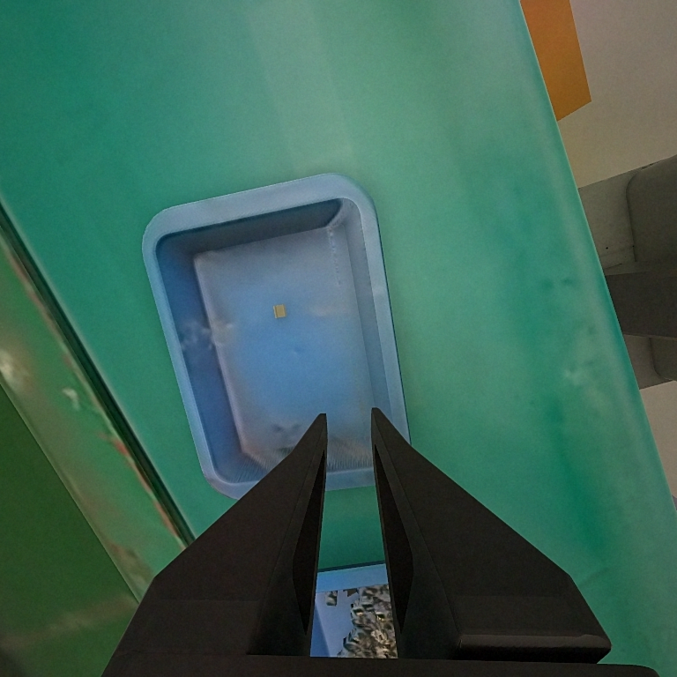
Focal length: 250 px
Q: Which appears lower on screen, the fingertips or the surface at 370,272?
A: the fingertips
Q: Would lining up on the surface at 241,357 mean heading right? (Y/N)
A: N
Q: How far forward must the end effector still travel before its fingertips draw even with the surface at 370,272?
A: 3.8 centimetres
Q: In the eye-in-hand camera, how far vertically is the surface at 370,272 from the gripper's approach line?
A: 5.7 centimetres up
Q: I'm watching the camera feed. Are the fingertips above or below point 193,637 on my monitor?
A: above
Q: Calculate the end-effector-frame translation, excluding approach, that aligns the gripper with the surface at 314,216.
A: 1.8 centimetres to the left, then 8.2 centimetres up
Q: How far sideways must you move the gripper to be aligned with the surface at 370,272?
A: 1.0 centimetres to the right
